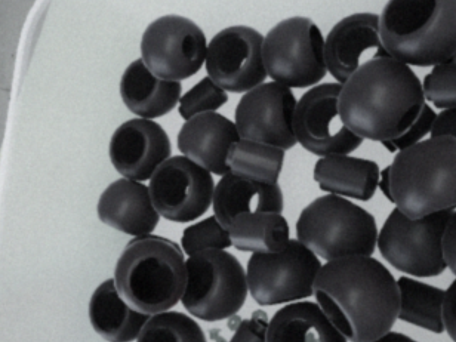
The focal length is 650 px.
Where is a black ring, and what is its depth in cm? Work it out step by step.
Position in the image: (125, 202)
Endpoints: (101, 192), (158, 220)
Apparent size = √((158 - 101)² + (220 - 192)²) = 64 px
Real size ≈ 1.7 cm
Depth = focal length · real size / apparent size = 650 · 1.7 / 64 = 17.3 cm
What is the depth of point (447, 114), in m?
0.132
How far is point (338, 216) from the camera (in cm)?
13.9
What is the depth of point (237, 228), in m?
0.147
